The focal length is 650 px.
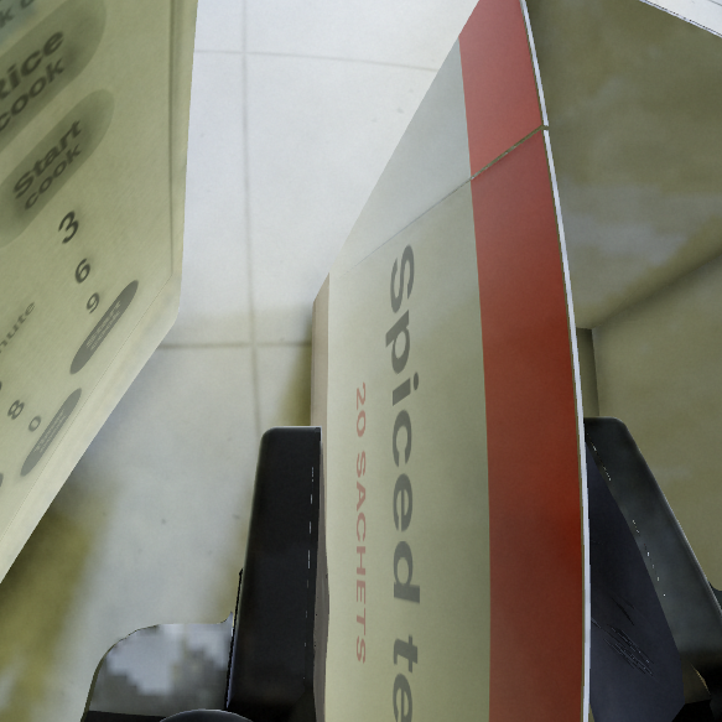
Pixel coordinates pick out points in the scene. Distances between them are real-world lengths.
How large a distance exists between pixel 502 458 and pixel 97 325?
0.061 m

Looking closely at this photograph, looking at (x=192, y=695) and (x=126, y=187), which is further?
(x=126, y=187)

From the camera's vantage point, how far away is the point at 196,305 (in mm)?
181

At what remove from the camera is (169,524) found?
0.533ft

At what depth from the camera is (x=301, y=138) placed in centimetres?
20.6

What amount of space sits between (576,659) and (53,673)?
0.484 ft

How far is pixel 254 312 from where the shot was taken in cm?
18.5

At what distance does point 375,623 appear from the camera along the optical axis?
0.105m

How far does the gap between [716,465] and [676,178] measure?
0.242 feet

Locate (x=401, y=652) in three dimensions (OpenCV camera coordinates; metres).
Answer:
(0.006, 0.044, 0.091)

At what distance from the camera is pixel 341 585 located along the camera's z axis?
5.18 inches

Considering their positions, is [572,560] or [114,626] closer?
[572,560]

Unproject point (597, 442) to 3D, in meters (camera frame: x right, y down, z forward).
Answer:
(0.026, 0.009, 0.069)

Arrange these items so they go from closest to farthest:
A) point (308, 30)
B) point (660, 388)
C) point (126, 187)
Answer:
point (126, 187) → point (660, 388) → point (308, 30)

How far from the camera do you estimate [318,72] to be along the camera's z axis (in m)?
0.215

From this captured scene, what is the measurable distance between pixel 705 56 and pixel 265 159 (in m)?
0.144

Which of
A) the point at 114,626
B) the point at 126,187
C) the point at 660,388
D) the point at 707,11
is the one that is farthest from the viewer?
the point at 707,11

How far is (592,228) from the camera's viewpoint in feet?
0.464

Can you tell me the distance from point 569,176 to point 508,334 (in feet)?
0.225

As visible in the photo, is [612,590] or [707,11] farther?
[707,11]

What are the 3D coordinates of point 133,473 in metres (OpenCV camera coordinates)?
(-0.060, 0.030, 0.164)

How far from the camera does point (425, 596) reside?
0.084 metres

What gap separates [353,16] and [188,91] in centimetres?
19.0
